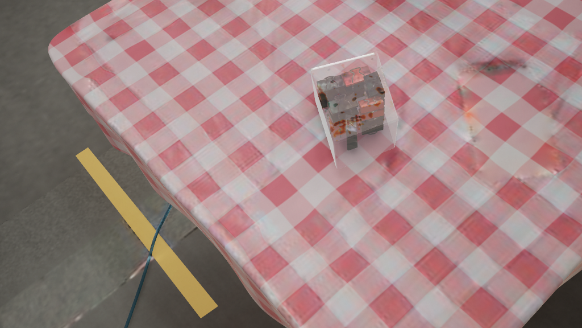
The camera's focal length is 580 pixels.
Operator: From the camera's point of view, how much farther is the spot at [256, 64] than the spot at [491, 238]? Tell me briefly.
Robot: Around 7.2 inches deeper.
Operator: What is the direct line distance between the spot at [232, 182] and the clear container near [362, 122]? Answer in a sentence.
Robot: It comes to 6.6 inches.
Operator: Tell me the distance from the viewpoint to the spot at [572, 54]. Answer in a sentence.
Robot: I'd say 28.4 inches.
Operator: which is deeper the clear container near [362, 122] or the spot at [202, 74]
Answer in a sentence.
Robot: The spot at [202, 74] is farther.
Operator: From where this photo was taken, how far away is the spot at [232, 182]? Tell me briefly.
Robot: 26.5 inches from the camera.
Operator: If I'm looking through this camera, how far away is the spot at [516, 164]? Tell me briefly.
Robot: Maybe 25.2 inches.
Operator: What's the range from the camera to the spot at [373, 23]? Tell me briefly.
Robot: Estimated at 31.3 inches.
